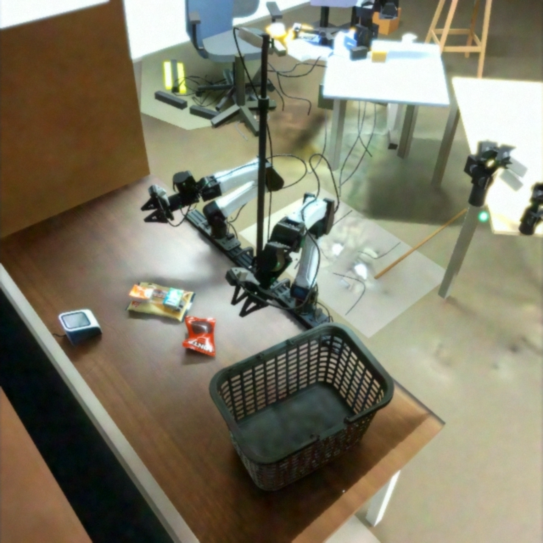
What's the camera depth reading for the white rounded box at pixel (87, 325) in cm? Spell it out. one hundred eighty-six centimetres
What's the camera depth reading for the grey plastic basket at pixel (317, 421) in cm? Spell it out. one hundred sixty-seven centimetres
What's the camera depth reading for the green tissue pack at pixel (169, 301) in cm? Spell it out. one hundred ninety-five centimetres
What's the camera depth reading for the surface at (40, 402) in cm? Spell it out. one hundred thirty-two centimetres
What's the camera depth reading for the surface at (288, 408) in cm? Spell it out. one hundred sixty-nine centimetres
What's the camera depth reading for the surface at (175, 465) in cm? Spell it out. one hundred fifty-nine centimetres
